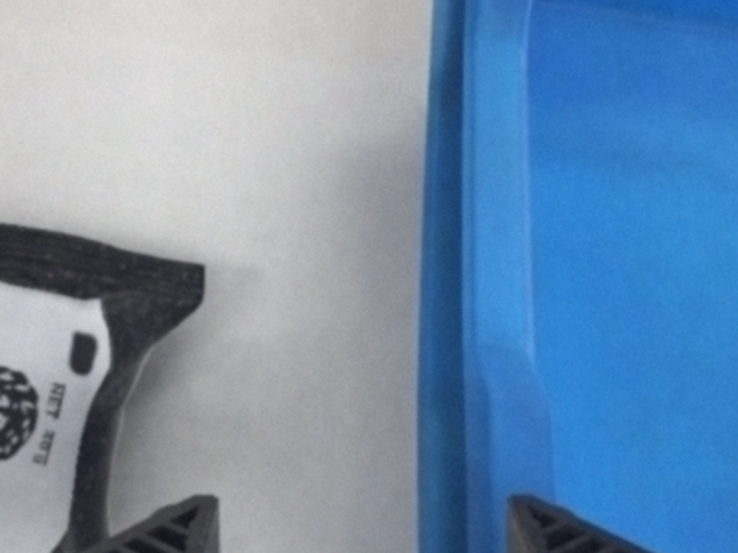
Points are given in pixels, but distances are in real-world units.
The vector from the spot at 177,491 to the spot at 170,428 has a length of 1.6 centimetres.
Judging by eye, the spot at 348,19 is 32.6 centimetres from the camera.
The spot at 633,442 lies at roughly 26.0 centimetres from the camera.
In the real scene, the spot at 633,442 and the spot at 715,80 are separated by 11.3 centimetres, point to point.
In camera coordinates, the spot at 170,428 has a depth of 27.1 centimetres.
